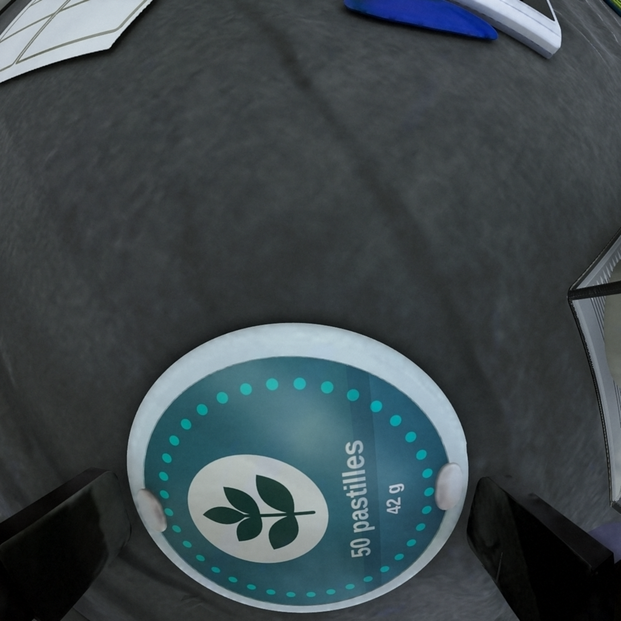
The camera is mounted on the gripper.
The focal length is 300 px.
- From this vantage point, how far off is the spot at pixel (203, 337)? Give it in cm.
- About 7.4 cm.
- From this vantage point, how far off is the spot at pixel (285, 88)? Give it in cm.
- About 7.6 cm.
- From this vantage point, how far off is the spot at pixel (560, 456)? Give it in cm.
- About 7.3 cm.
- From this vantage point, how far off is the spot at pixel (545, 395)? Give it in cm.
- About 7.3 cm.
